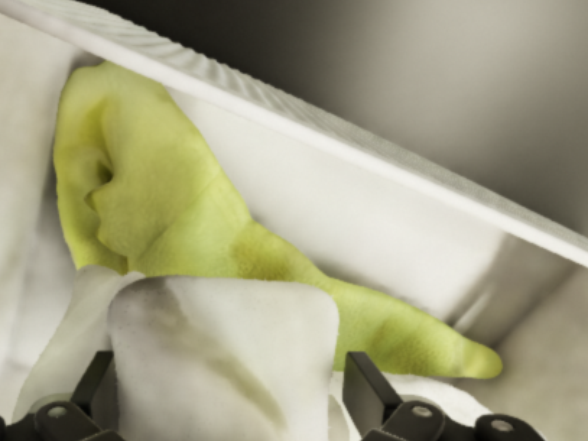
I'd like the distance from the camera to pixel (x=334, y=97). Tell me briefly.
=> About 27.2 centimeters.
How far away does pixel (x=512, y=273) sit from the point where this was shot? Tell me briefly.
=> Around 34.5 centimeters.
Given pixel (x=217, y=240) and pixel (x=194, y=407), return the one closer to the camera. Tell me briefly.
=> pixel (x=194, y=407)
